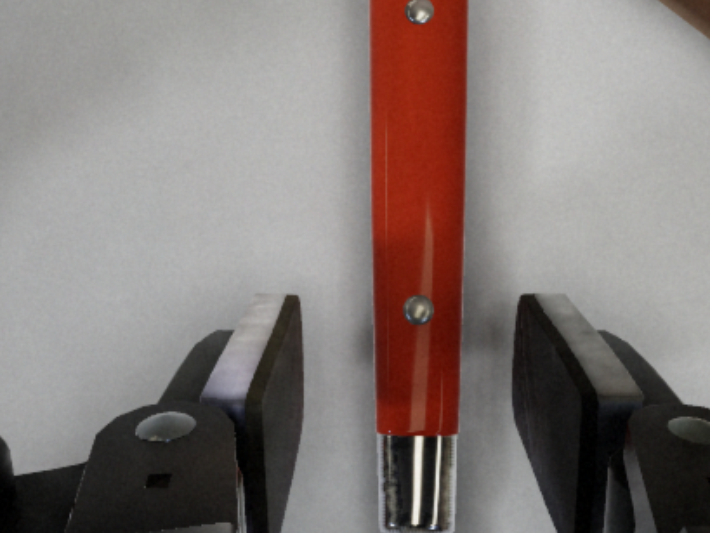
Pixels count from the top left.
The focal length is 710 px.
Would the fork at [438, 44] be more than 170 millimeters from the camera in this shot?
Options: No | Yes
No
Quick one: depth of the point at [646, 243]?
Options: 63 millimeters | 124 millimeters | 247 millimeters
124 millimeters
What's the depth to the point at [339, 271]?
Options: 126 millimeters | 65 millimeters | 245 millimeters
126 millimeters
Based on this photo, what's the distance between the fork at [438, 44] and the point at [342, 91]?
21 millimeters
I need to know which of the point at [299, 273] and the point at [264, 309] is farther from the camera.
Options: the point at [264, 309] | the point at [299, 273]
the point at [299, 273]
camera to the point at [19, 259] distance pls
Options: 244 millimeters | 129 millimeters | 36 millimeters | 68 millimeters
129 millimeters
